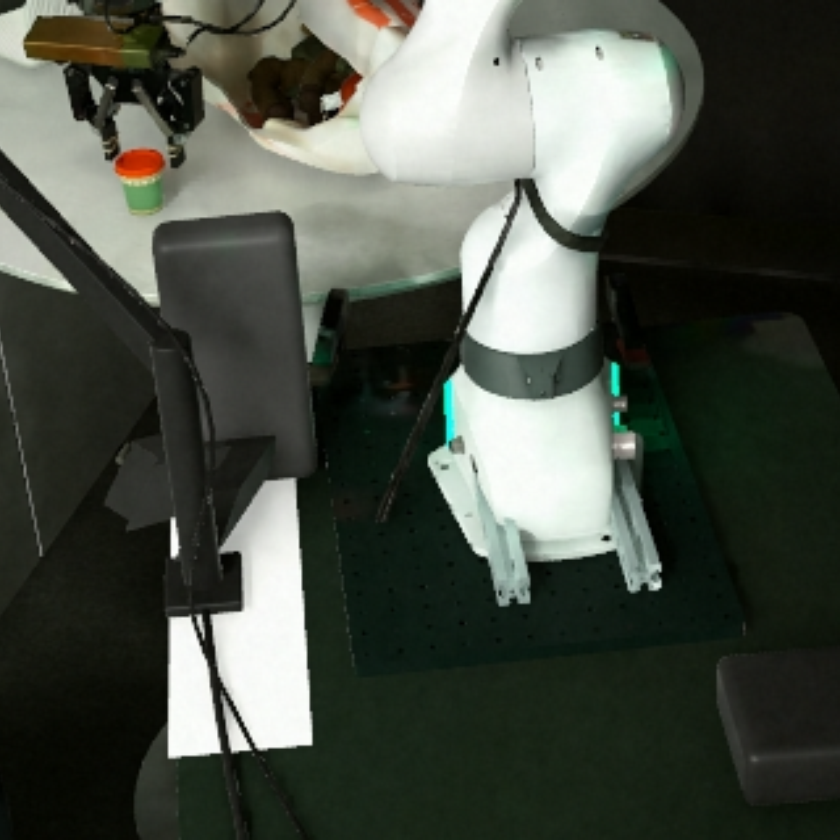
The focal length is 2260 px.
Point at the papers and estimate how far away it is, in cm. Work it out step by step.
Pixel: (282, 715)
Edges: (212, 617), (304, 611)
Apparent size = √((304 − 212)² + (617 − 611)²) = 92 px
True size ≈ 7.5 cm
Distance = focal length × true size ÷ apparent size = 2260 × 7.5 ÷ 92 = 184.2 cm
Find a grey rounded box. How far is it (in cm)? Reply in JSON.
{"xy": [807, 744], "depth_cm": 157.5}
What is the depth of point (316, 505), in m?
1.95
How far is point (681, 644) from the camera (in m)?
1.75
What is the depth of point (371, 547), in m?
1.87
